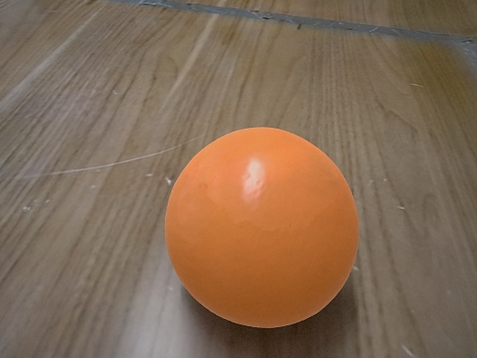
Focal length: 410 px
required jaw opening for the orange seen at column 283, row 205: 0.069 m
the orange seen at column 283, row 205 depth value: 0.129 m
